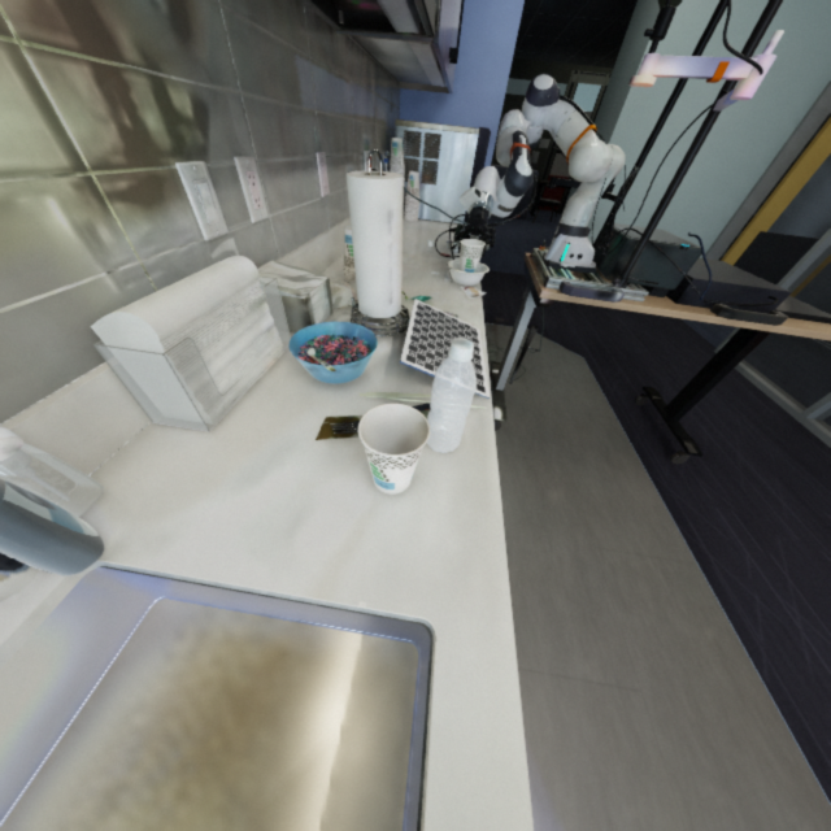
Question: whats closer to the camera the patterned paper cup at (405, 440) or the paper towel roll at (384, 301)
Answer: the patterned paper cup

Question: Does the paper towel roll at (384, 301) measure wider than 4 cm across? Reply YES or NO.
Answer: YES

Question: Would a 19 cm slot accommodate the patterned paper cup at (405, 440) widthwise? Reply YES or NO.
Answer: YES

Question: Whats the length of the patterned paper cup at (405, 440)
Roughly is fine.
Answer: about 11 cm

Question: If I drew a straight line from the plastic water bottle at (455, 375) to the paper towel roll at (384, 301), how long would it be? Roughly is fine.
Answer: about 42 cm

